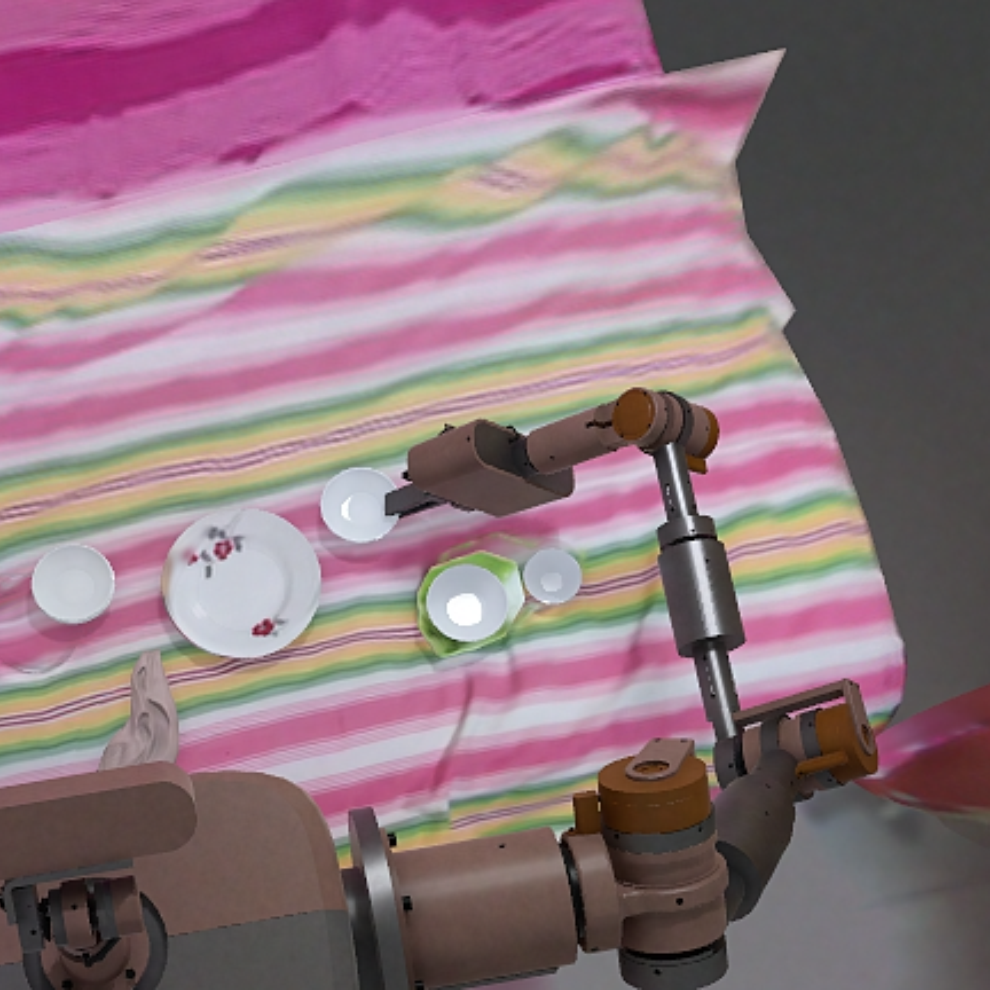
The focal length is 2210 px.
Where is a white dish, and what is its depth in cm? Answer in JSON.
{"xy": [468, 590], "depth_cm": 214.3}
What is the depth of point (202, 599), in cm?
214.4
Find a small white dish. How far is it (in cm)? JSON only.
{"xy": [342, 493], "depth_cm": 217.2}
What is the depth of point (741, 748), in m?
1.85
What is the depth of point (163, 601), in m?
2.12
